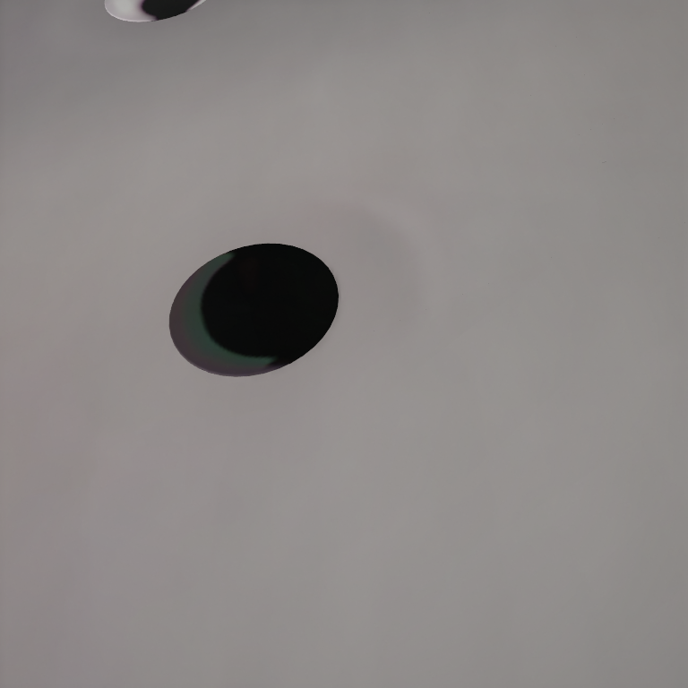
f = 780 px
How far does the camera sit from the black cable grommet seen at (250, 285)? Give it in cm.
Looks like 22.2 cm.
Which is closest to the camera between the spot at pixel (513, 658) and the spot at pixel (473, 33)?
Going with the spot at pixel (513, 658).
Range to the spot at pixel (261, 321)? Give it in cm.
The depth is 21.3 cm.
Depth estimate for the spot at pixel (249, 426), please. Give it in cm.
Its depth is about 19.3 cm.
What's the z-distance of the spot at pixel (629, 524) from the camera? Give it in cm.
The depth is 16.4 cm.
